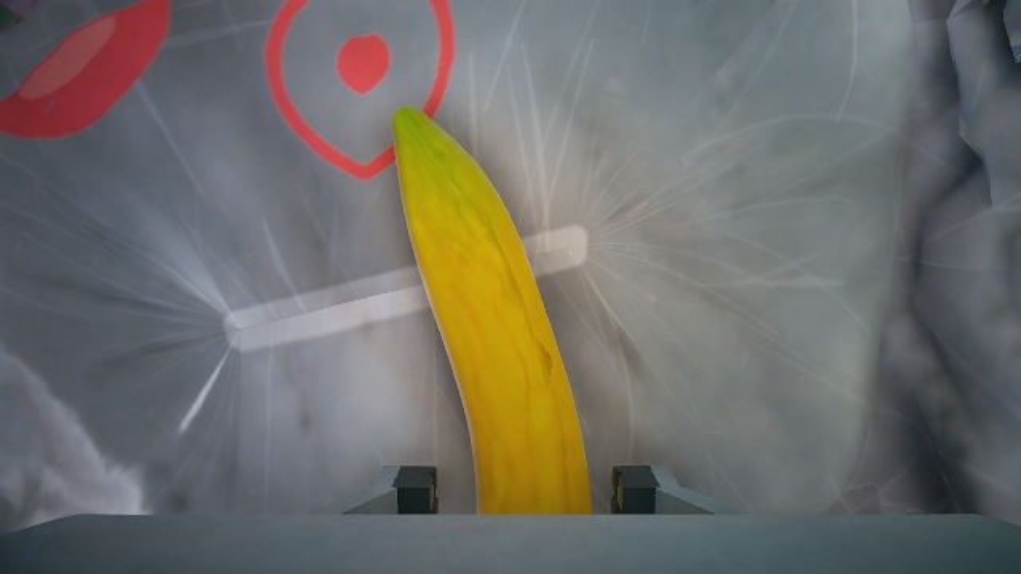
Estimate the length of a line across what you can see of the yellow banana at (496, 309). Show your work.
Real size: about 2.7 cm
Edges: (437, 325), (540, 299)
Size in pixels = sqrt((540 - 437)^2 + (325 - 299)^2) = 106 px
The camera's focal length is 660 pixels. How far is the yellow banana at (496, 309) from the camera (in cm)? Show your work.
Distance = focal length * real size / size in pixels = 660 * 2.7 / 106 = 16.8 cm
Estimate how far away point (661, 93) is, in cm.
17.3
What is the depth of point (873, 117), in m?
0.173
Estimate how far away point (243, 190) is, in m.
0.178
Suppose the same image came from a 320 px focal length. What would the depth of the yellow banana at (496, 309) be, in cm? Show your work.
Distance = focal length * real size / size in pixels = 320 * 2.7 / 106 = 8.2 cm
